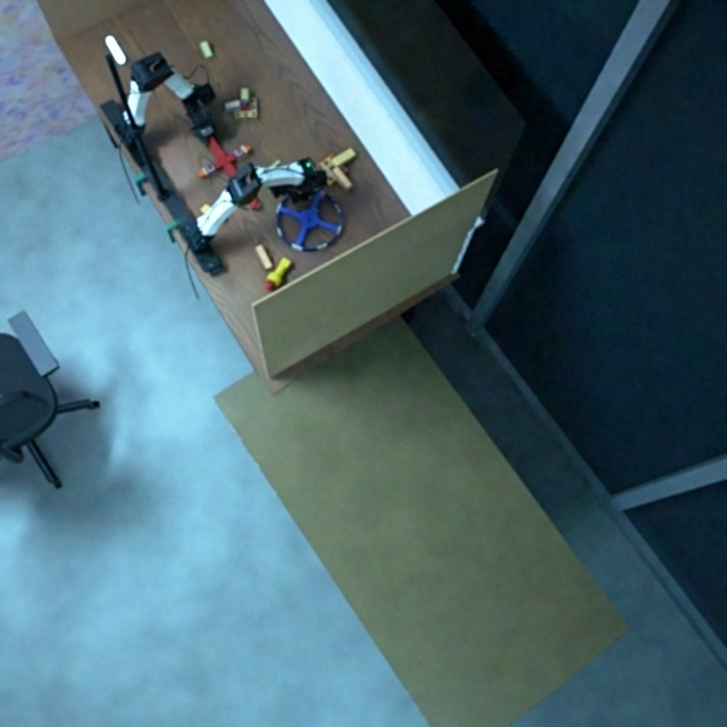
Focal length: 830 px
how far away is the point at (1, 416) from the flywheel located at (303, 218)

About 1.29 m.

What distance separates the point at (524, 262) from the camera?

Somewhere near 3.11 m.

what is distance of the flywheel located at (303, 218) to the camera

The depth is 3.19 m.

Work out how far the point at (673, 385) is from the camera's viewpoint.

2.68 m.

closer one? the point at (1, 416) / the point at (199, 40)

The point at (1, 416) is nearer the lens.

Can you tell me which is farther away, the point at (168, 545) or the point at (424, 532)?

The point at (168, 545), it's more distant.

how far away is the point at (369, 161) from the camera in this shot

It's 3.30 m away.

